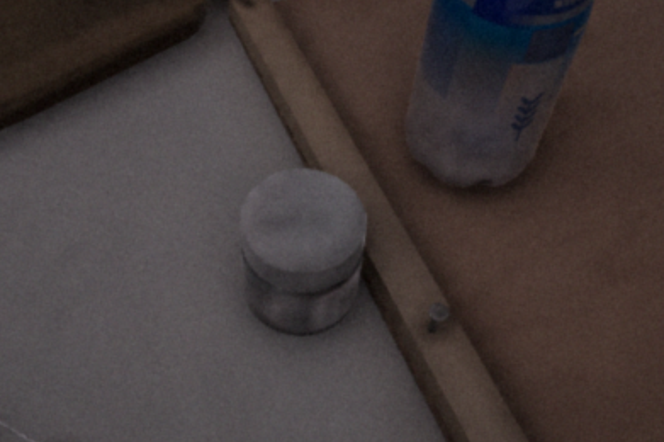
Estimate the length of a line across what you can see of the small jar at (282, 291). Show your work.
True size ≈ 4.8 cm
Edge pixels: (242, 290), (356, 294)
Size in the image = √((356 − 242)² + (294 − 290)²) = 114 px
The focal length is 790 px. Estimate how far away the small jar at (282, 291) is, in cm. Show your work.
Depth = focal length × true size ÷ size in the image = 790 × 4.8 ÷ 114 = 33.3 cm
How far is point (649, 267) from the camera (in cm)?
35.7
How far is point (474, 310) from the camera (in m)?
0.343
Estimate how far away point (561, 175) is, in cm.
38.6
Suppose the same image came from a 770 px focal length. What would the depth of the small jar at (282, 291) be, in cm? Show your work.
Depth = focal length × true size ÷ size in the image = 770 × 4.8 ÷ 114 = 32.4 cm
